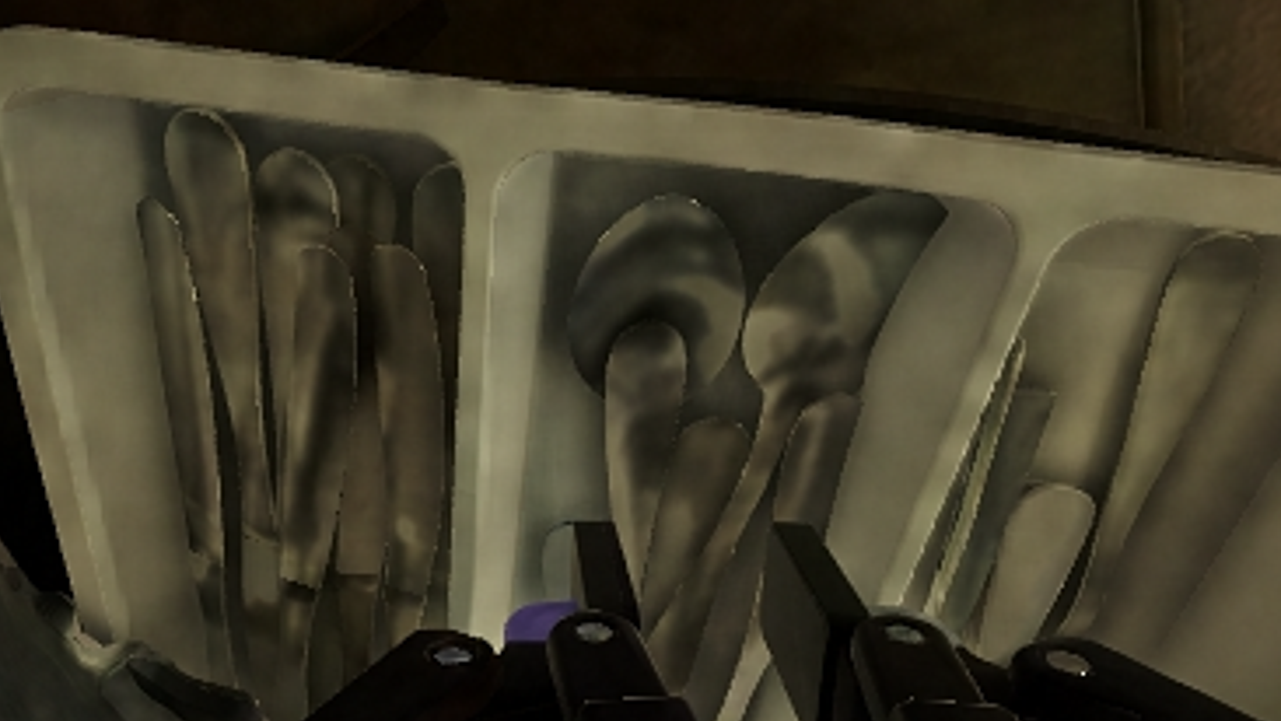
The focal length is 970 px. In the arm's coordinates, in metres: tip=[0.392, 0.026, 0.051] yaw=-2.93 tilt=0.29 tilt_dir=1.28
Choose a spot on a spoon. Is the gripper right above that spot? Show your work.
Spoon: at (649, 369)
Going straight down, the gripper lands at: (688, 379)
Gap right in the picture: about -0.010 m
Gap up in the picture: about 0.006 m
Picture right, in the arm's axes = (cos(yaw), sin(yaw)) = (cos(-2.93), sin(-2.93)) = (-0.978, -0.210)
Picture up, in the arm's axes = (-sin(yaw), cos(yaw)) = (0.210, -0.978)
Move = gap right * picture right + gap up * picture up = -0.010 * (-0.978, -0.210) + 0.006 * (0.210, -0.978) = (0.011, -0.004) m
New position = tip + move = (0.392, 0.026) + (0.011, -0.004) = (0.403, 0.022) m
Distance to move = sqrt(0.011^2 + (-0.004)^2) = 0.012 m
Lined up (within 0.02 m)? 0.012 < 0.02, so yes
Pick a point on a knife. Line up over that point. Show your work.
Knife: at (320, 404)
Going straight down, the gripper lands at: (688, 379)
Gap right in the picture: about -0.088 m
Gap up in the picture: about -0.009 m
Picture right, in the arm's axes = (cos(yaw), sin(yaw)) = (cos(-2.93), sin(-2.93)) = (-0.978, -0.210)
Picture up, in the arm's axes = (-sin(yaw), cos(yaw)) = (0.210, -0.978)
Move = gap right * picture right + gap up * picture up = -0.088 * (-0.978, -0.210) + (-0.009) * (0.210, -0.978) = (0.084, 0.027) m
New position = tip + move = (0.392, 0.026) + (0.084, 0.027) = (0.476, 0.053) m
Distance to move = sqrt(0.084^2 + 0.027^2) = 0.088 m
Lined up to begin with (within 0.02 m)? 0.088 >= 0.02, so no
